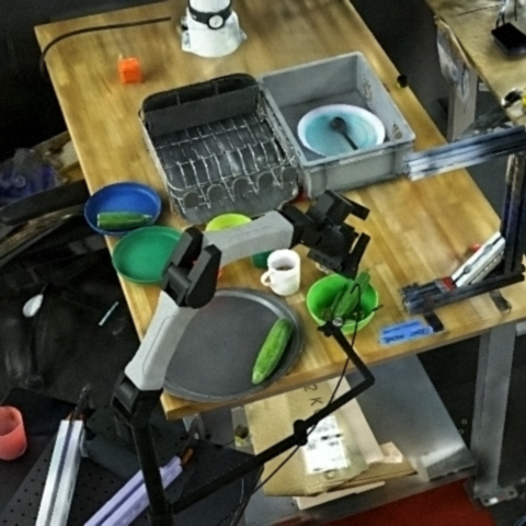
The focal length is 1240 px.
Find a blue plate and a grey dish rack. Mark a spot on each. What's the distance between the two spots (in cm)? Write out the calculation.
Blue plate: at (114, 193), depth ≈ 308.8 cm
Grey dish rack: at (192, 198), depth ≈ 290.7 cm
Offset in the image plane ≈ 21.9 cm
Depth offset = 308.8 − 290.7 = 18.1 cm
Distance = √(offset in the image plane² + depth offset²) = √(21.9² + 18.1²) = 28.4 cm
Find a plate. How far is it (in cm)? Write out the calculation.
Pixel: (317, 125)
Opposite edges: (299, 138), (378, 118)
Apparent size = √((378 − 299)² + (138 − 118)²) = 81 px
Physical size ≈ 22.4 cm
Depth = focal length × physical size ÷ apparent size = 1240 × 22.4 ÷ 81 = 342.9 cm
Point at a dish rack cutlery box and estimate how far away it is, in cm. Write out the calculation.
Pixel: (191, 99)
Opposite edges: (143, 117), (258, 88)
Apparent size = √((258 − 143)² + (117 − 88)²) = 119 px
Physical size ≈ 30.0 cm
Depth = focal length × physical size ÷ apparent size = 1240 × 30.0 ÷ 119 = 312.6 cm
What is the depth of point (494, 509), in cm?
331.4
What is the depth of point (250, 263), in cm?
291.2
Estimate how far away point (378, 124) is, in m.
3.238
